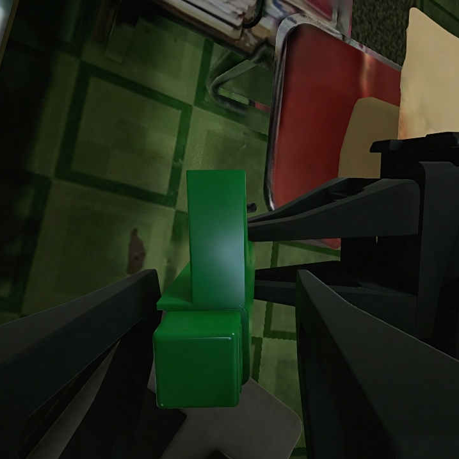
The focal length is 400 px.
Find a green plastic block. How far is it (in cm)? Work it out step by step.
Location: (218, 340)
Edges: (198, 407), (210, 169)
Apparent size = sqrt((210 - 198)**2 + (407 - 169)**2) = 238 px
Actual size ~ 4.5 cm
Depth = focal length * actual size / apparent size = 400 * 4.5 / 238 = 7.6 cm
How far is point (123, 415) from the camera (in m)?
0.088
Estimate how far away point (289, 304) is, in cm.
16.1
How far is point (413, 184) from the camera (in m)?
0.150
